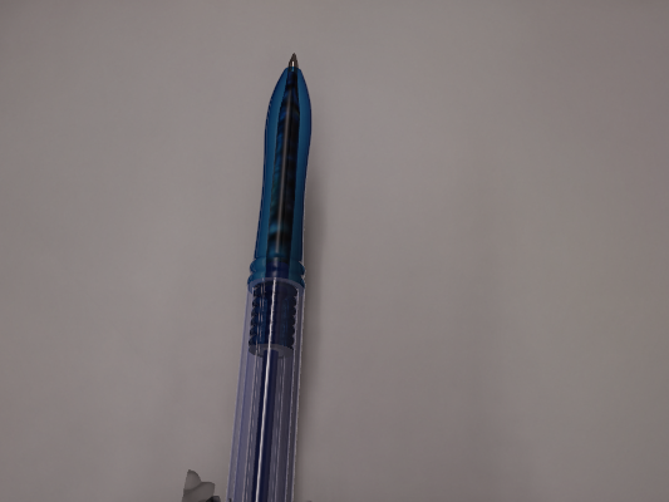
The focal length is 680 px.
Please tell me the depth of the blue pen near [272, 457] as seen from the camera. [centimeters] 10.3 centimeters
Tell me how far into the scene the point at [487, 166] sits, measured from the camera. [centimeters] 17.9 centimeters
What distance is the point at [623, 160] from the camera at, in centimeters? 18.1 centimeters
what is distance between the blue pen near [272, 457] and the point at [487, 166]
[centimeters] 10.5 centimeters
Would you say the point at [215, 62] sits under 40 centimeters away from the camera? yes
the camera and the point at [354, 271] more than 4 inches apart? yes
